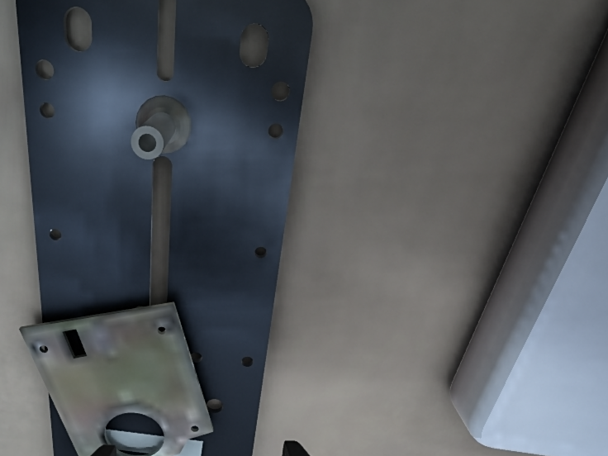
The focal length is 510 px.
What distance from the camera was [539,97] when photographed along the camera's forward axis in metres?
0.151

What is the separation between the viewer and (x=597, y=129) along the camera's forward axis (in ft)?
0.451

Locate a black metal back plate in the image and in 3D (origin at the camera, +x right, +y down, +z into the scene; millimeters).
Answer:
(111, 220), at (-56, -2, 141)

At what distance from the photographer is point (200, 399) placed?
0.523 feet

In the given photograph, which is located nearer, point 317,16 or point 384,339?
point 317,16

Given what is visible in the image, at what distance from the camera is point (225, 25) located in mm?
130

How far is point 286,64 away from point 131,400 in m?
0.113

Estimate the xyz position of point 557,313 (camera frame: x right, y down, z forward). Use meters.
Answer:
(0.066, 0.024, 0.145)

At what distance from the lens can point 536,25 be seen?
14.5 cm

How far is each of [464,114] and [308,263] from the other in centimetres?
5.9

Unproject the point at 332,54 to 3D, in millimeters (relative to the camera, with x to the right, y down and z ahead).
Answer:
(6, -44, 140)

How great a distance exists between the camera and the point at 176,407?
0.159 meters

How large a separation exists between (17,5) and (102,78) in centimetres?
2.5

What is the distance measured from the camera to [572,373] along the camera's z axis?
0.152 m

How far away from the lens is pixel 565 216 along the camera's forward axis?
0.462ft

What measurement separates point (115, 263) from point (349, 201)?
2.84 inches

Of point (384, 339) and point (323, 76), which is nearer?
point (323, 76)
